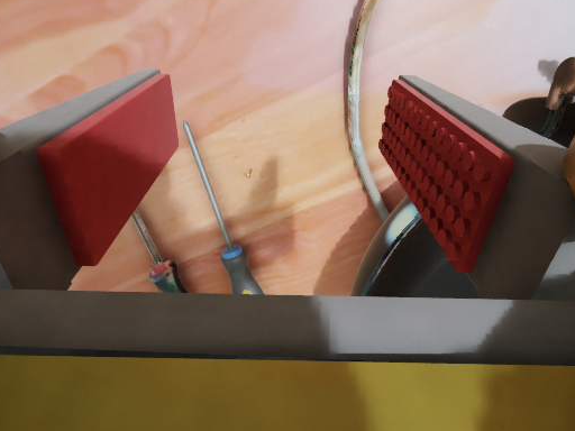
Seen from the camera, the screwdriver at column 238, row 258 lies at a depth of 10 inches.
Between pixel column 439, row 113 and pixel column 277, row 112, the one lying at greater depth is pixel column 277, row 112.
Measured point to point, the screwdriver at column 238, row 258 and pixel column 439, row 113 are 8 inches apart.
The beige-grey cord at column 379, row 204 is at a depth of 10 inches.
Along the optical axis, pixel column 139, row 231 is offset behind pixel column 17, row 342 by 10 inches.
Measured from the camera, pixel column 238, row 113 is 9 inches away.
